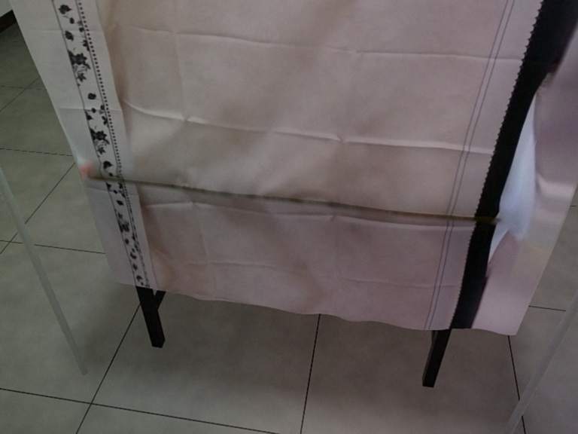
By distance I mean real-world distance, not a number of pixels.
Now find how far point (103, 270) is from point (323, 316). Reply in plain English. Around 3 feet.
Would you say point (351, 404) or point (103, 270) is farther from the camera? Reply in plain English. Point (103, 270) is further.
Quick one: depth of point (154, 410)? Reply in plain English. Depth: 5 feet.
